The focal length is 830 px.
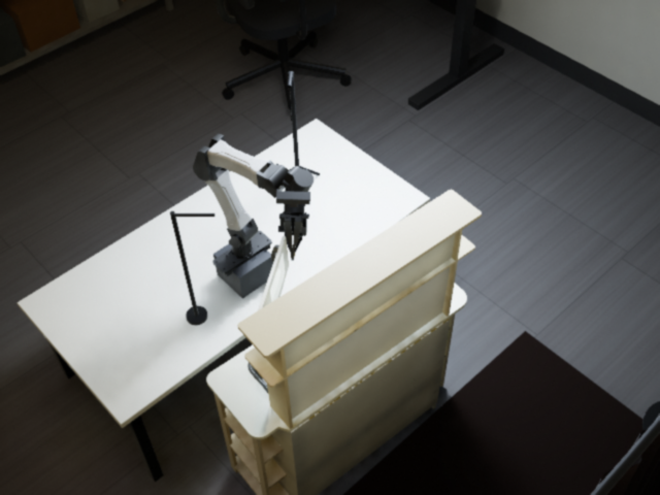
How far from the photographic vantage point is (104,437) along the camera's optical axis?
2901mm

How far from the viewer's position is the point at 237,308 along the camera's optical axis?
8.868ft

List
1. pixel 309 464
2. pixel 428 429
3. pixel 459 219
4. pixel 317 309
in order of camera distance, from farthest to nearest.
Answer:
pixel 428 429 → pixel 309 464 → pixel 459 219 → pixel 317 309

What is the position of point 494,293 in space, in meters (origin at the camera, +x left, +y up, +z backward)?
(-0.653, -0.182, -3.284)

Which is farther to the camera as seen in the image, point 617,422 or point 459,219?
point 617,422

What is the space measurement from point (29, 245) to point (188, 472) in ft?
4.263

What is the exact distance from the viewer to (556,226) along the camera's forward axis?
351.2 cm

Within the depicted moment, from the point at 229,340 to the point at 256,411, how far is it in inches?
14.11

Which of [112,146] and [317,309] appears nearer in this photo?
[317,309]

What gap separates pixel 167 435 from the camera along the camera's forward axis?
2902mm

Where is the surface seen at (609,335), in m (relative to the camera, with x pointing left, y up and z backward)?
(-1.064, -0.335, -3.142)

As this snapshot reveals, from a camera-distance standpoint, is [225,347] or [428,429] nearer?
[225,347]

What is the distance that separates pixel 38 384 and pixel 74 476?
1.383ft

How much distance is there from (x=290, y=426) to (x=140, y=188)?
5.846 ft

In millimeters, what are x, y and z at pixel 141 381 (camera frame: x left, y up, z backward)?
(576, -409, -2530)

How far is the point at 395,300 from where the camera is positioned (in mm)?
2238

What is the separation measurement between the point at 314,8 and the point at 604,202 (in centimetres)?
155.9

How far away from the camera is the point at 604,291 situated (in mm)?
3281

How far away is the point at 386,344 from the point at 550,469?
83.0 centimetres

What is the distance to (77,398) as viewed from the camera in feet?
9.863

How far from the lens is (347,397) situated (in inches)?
94.27

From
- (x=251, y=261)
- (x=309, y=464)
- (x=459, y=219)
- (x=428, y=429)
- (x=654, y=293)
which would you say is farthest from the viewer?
(x=654, y=293)

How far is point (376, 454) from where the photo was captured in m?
2.841
